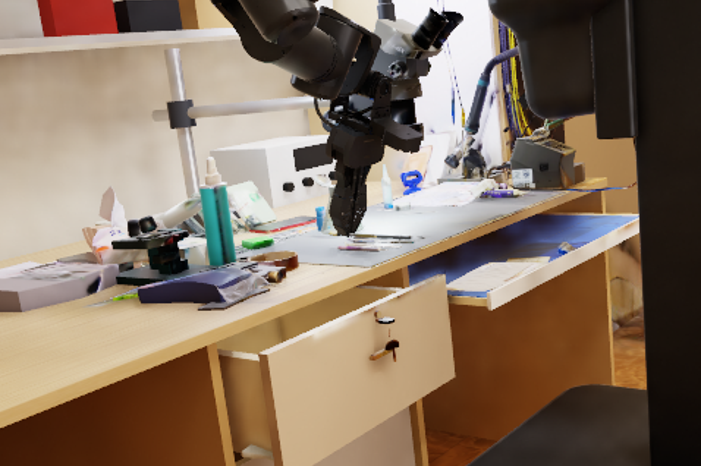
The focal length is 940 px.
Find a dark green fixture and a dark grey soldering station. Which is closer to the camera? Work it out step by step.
Dark green fixture: at (163, 248), depth ≈ 150.9 cm
Dark grey soldering station: at (552, 167), depth ≈ 203.3 cm
Depths: 150.9 < 203.3
Closer: dark green fixture
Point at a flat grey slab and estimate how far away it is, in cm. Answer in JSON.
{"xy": [71, 287], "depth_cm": 146.1}
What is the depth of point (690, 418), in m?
1.44
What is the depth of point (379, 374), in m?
1.40
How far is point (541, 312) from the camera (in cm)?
232.2
